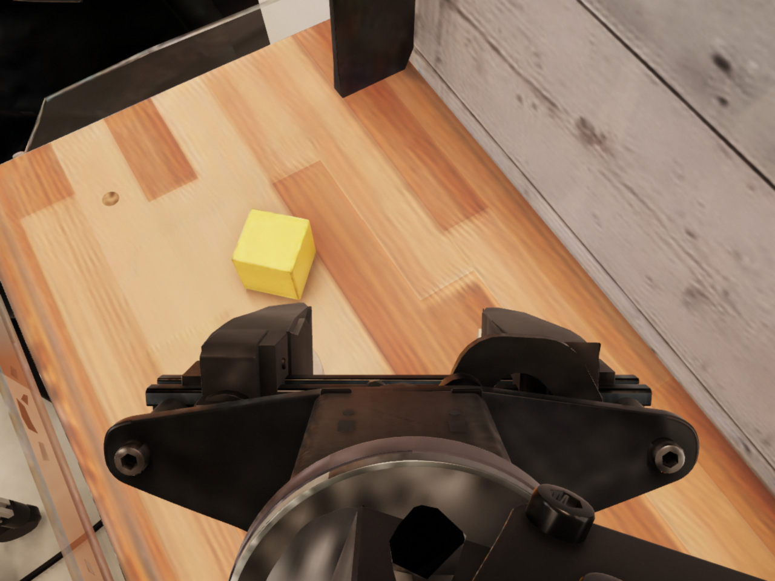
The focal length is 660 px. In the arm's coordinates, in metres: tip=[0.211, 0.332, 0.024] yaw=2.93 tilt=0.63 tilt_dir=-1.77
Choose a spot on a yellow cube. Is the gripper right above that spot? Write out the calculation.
Yellow cube: at (286, 258)
Where the gripper would land: (394, 446)
Gap right in the image ≈ -0.048 m
Gap up in the image ≈ 0.079 m
Image right, in the arm's axes = (cos(yaw), sin(yaw)) = (cos(2.93), sin(2.93)) = (-0.978, 0.210)
Image up, in the arm's axes = (-sin(yaw), cos(yaw)) = (-0.210, -0.978)
Move = gap right × image right + gap up × image up = -0.048 × (-0.978, 0.210) + 0.079 × (-0.210, -0.978) = (0.030, -0.087) m
Goal = tip + move = (0.211, 0.332) + (0.030, -0.087) = (0.241, 0.245) m
Distance to move = √(0.030² + (-0.087)²) = 0.092 m
Lined up (within 0.02 m)? 0.092 ≥ 0.02, so no
